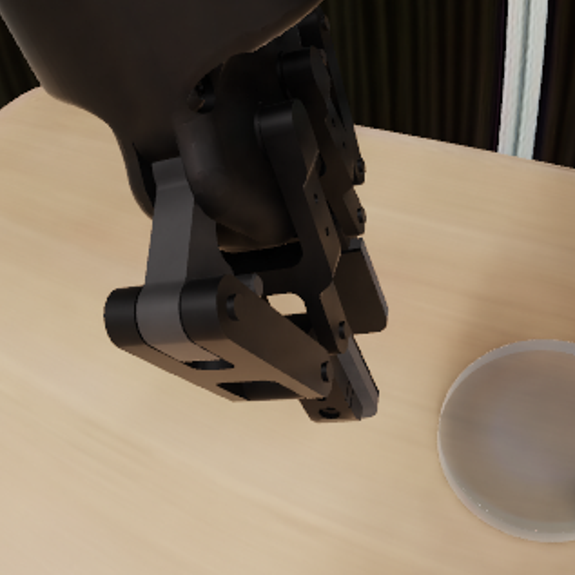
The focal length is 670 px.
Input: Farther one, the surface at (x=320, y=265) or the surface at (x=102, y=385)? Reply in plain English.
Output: That's the surface at (x=102, y=385).
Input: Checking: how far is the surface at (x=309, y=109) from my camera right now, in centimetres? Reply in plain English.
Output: Around 16.5 centimetres.
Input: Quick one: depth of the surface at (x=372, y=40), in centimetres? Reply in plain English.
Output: Looks like 101.8 centimetres.
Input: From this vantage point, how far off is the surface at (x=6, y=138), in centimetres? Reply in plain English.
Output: 49.5 centimetres.
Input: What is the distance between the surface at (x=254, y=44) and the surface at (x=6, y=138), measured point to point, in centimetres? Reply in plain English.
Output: ~44.6 centimetres
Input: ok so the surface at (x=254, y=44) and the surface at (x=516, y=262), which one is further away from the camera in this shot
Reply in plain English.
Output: My answer is the surface at (x=516, y=262).
